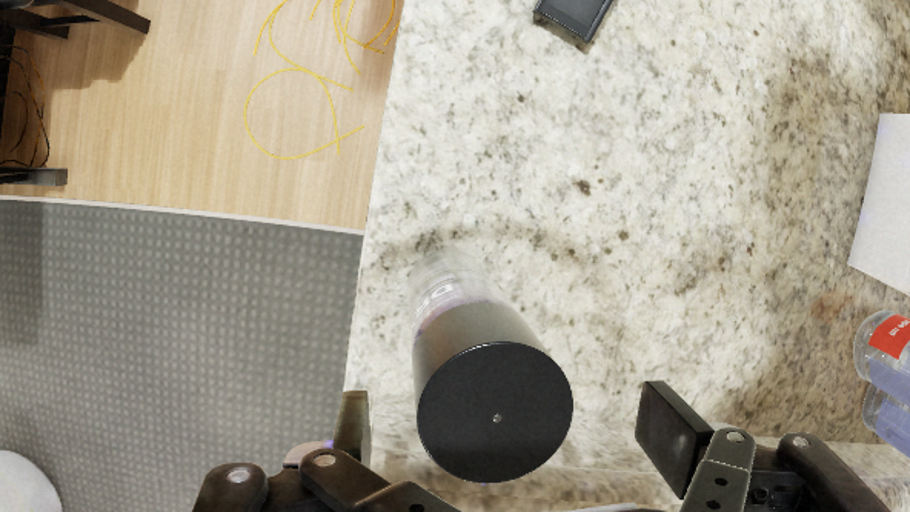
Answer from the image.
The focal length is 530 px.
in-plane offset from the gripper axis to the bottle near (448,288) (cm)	1.3 left / 1.9 up
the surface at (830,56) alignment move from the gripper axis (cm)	29.6 right / 18.7 up
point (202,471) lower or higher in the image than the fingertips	lower
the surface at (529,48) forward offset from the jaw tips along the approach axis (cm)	16.8
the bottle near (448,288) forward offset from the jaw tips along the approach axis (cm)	6.8
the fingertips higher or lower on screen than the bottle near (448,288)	lower
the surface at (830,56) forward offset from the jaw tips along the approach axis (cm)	17.0
